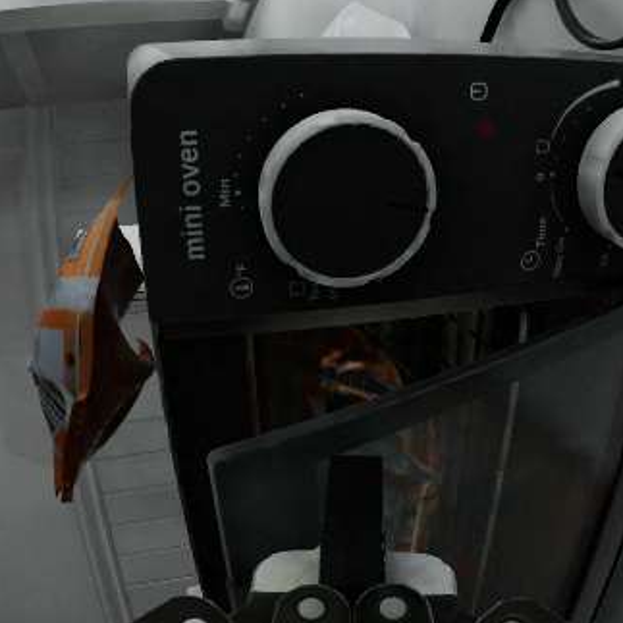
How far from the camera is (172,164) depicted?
5.77 inches

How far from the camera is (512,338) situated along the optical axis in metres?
0.323

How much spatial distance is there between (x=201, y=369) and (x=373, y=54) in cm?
10.2

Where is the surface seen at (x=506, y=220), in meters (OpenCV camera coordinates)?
(0.055, -0.025, 0.168)

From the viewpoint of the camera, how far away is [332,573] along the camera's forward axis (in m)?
0.102

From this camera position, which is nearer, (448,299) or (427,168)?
(427,168)

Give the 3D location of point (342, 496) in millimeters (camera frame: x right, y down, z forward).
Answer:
(6, 37, 121)

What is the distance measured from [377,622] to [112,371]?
167mm

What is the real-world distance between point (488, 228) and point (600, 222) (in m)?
0.032

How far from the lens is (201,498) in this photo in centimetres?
20.6

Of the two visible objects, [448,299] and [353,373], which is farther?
[353,373]

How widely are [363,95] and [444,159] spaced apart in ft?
0.092

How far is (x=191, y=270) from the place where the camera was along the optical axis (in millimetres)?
159

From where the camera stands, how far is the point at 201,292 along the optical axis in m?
0.162

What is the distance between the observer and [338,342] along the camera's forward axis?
31.8 centimetres

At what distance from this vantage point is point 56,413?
288mm
